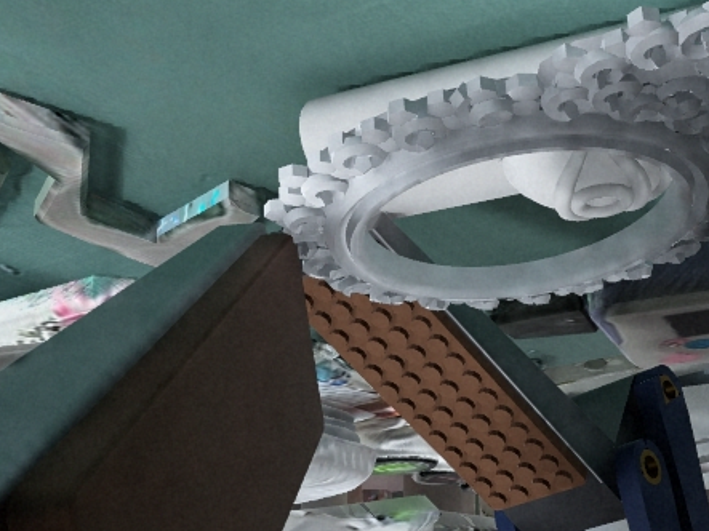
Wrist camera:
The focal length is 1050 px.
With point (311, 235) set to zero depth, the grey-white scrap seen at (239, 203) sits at 8 cm.
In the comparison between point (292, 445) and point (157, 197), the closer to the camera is point (292, 445).
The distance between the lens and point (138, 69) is 15 cm.
